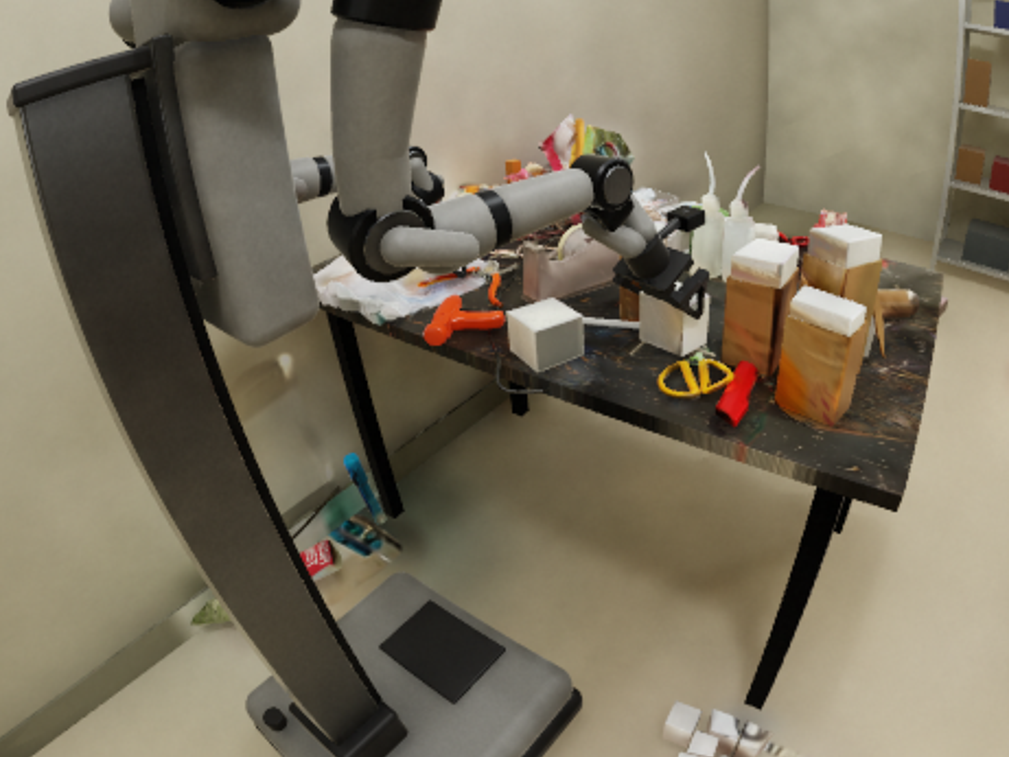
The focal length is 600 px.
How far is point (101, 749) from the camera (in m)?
0.826
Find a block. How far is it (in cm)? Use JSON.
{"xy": [806, 366], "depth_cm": 68.9}
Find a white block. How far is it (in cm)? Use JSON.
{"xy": [532, 338], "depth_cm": 81.8}
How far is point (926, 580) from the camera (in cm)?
122.7
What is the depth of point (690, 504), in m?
1.565
